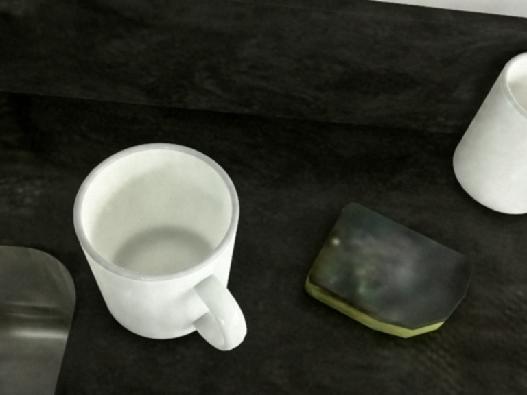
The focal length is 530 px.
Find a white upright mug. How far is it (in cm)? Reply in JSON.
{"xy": [131, 203], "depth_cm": 30.5}
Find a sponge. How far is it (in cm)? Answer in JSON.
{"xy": [350, 280], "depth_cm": 32.3}
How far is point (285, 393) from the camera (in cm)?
30.1
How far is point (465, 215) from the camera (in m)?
0.38
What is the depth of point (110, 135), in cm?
39.0
